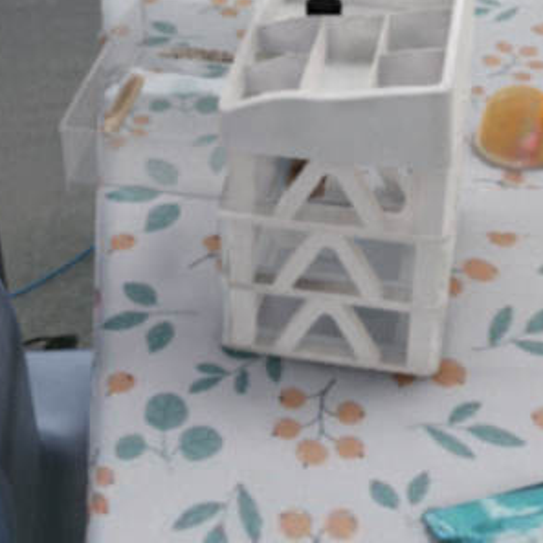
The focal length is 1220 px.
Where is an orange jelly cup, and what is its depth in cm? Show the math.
Pixel: (510, 110)
Opposite edges: (504, 168), (542, 91)
Apparent size = √((542 - 504)² + (168 - 91)²) = 86 px
True size ≈ 7.7 cm
Distance from the camera = focal length × true size / apparent size = 1220 × 7.7 / 86 = 109.2 cm
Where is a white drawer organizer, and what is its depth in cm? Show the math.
Pixel: (305, 285)
Opposite edges: (60, 121), (462, 162)
Apparent size = √((462 - 60)² + (162 - 121)²) = 404 px
True size ≈ 28.6 cm
Distance from the camera = focal length × true size / apparent size = 1220 × 28.6 / 404 = 86.4 cm
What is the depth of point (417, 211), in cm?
84.3
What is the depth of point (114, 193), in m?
1.082
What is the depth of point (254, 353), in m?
0.915
